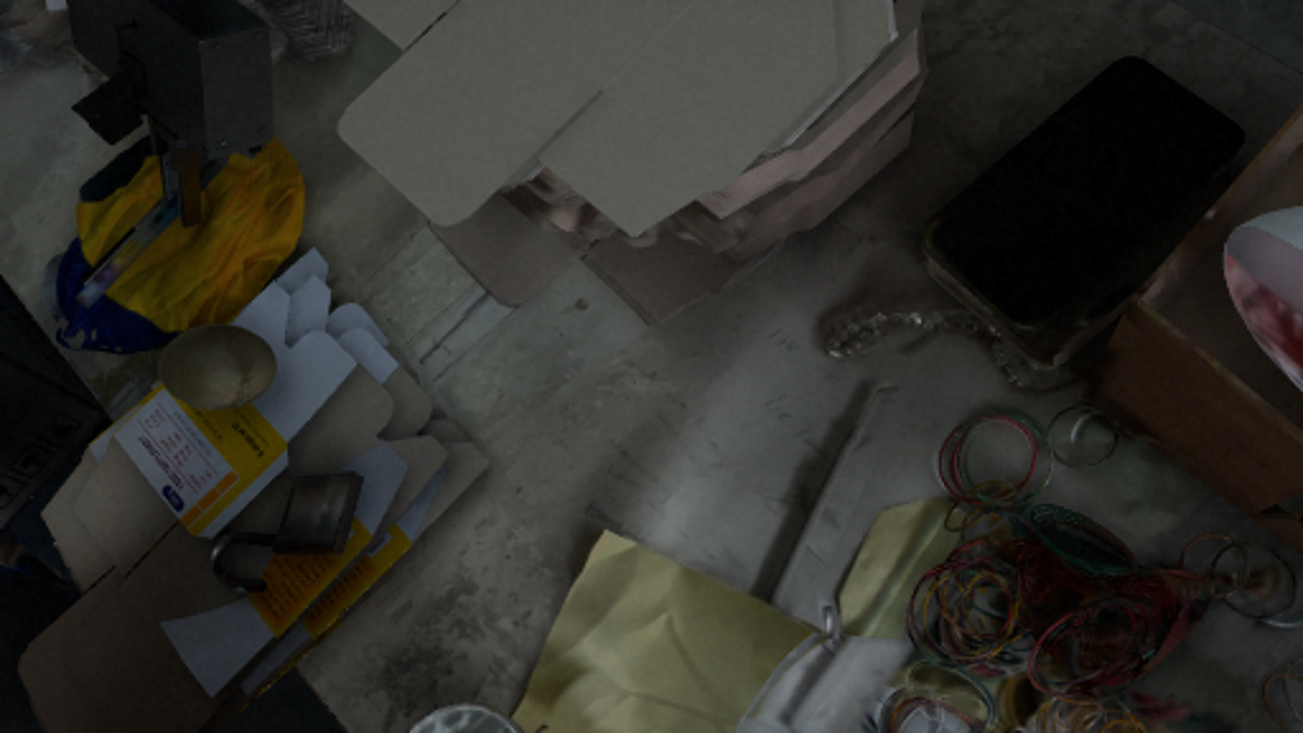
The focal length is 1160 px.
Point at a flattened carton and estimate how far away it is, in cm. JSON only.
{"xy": [72, 708], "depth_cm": 64.2}
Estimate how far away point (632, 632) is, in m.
0.59
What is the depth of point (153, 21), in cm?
62.8
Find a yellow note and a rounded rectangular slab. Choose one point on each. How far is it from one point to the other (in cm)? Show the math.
Yellow note: at (925, 538), depth ≈ 57.6 cm
Rounded rectangular slab: at (1156, 245), depth ≈ 58.9 cm
Offset across the image ≈ 19.0 cm
Depth offset = 58.9 - 57.6 = 1.3 cm
Straight-line distance = √(offset across the image² + depth offset²) = √(19.0² + 1.3²) = 19.0 cm
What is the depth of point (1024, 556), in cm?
55.6
